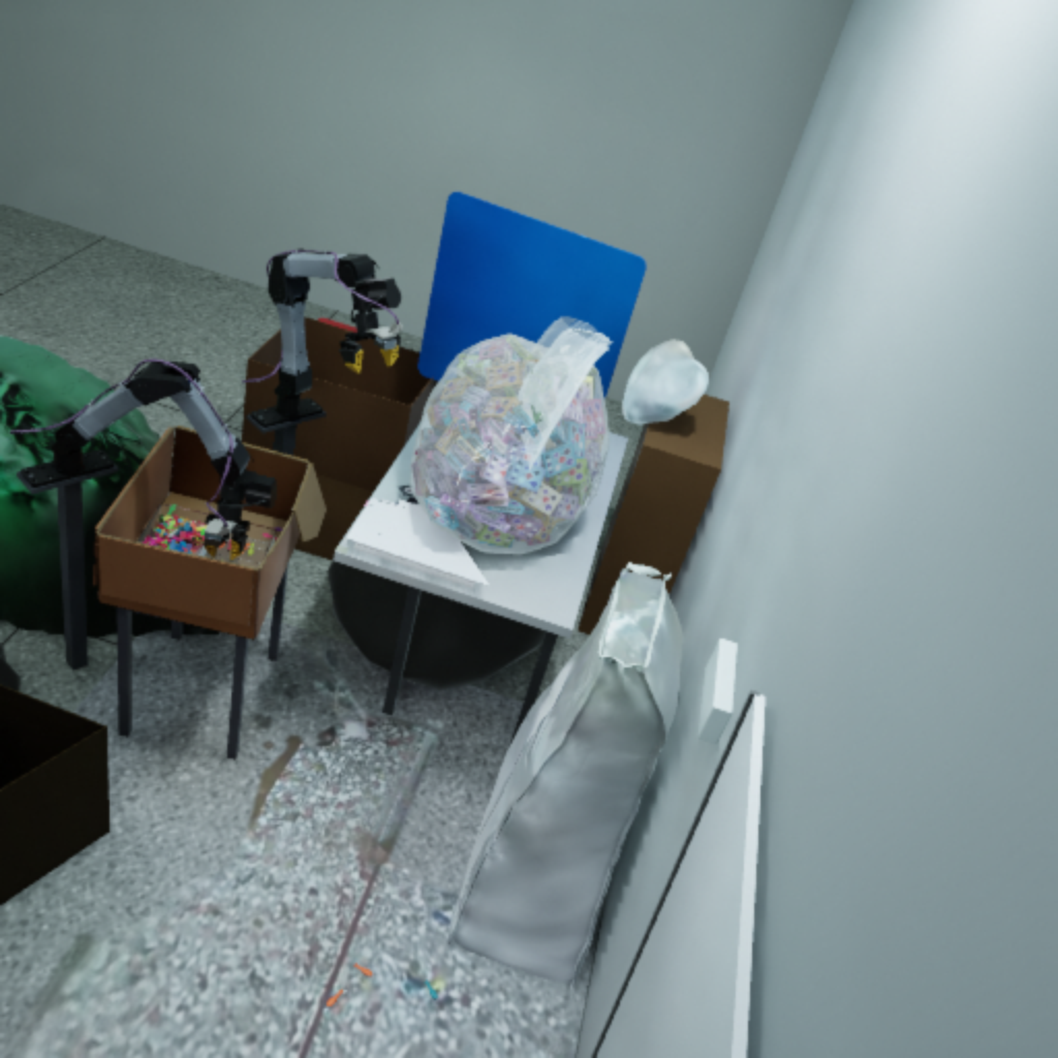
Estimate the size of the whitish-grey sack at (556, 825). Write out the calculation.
True size ≈ 99.9 cm
Edges: (505, 965), (651, 568)
Size in pixels = sqrt((651 - 505)^2 + (965 - 568)^2) = 423 px
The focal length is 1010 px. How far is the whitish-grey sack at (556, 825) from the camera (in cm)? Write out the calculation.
Depth = focal length * true size / size in pixels = 1010 * 99.9 / 423 = 238.5 cm
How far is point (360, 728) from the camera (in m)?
2.863
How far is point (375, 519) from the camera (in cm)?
248.6
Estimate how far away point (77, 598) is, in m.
2.648
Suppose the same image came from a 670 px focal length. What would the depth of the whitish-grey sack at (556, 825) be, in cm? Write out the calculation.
Depth = focal length * true size / size in pixels = 670 * 99.9 / 423 = 158.2 cm
